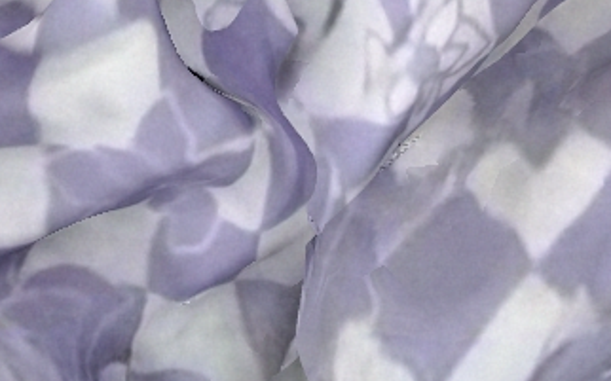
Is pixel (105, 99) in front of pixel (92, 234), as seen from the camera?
Yes.
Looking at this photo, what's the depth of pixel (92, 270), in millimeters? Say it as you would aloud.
One hundred thirty-nine millimetres.
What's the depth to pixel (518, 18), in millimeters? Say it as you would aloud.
One hundred forty-seven millimetres.
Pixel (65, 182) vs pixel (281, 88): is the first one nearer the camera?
Yes.
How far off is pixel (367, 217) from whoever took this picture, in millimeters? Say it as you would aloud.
One hundred thirty-one millimetres.
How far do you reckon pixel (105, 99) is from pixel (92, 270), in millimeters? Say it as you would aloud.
Thirty-five millimetres.
